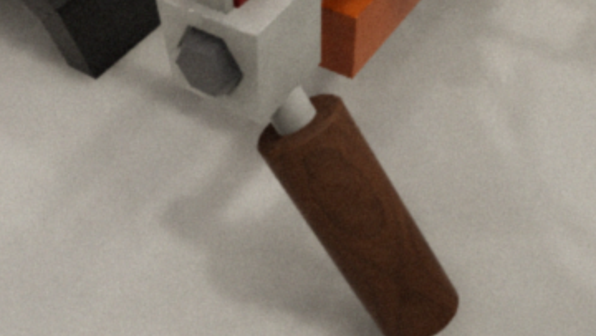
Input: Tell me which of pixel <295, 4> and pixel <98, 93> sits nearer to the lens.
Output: Pixel <295, 4>
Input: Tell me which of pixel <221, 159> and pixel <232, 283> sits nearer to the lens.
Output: Pixel <232, 283>
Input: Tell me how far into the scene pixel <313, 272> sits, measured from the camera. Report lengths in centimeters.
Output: 23.8 centimetres
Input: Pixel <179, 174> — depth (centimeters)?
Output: 26.8 centimetres
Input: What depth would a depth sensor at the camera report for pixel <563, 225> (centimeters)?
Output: 25.0 centimetres
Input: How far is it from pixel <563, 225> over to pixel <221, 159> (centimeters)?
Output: 13.3 centimetres
